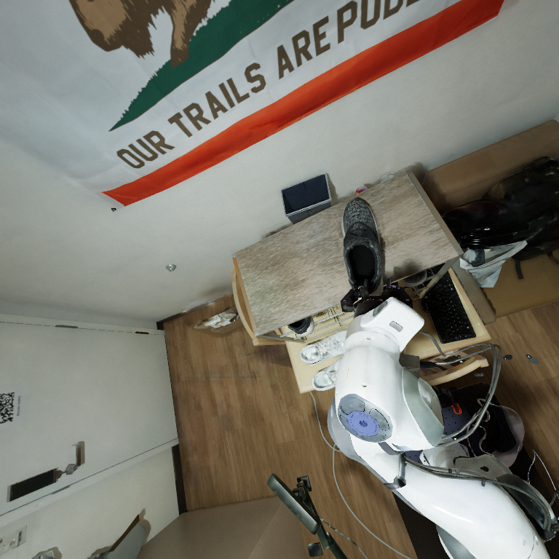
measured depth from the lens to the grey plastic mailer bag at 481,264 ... 1.28 meters.
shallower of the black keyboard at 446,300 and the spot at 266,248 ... The spot at 266,248.
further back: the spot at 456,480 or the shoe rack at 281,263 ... The shoe rack at 281,263.
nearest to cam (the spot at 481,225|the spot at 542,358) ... The spot at 481,225.
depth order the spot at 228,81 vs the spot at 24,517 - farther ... The spot at 24,517.
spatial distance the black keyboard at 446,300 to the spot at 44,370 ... 2.22 meters.
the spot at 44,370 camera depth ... 1.57 meters.
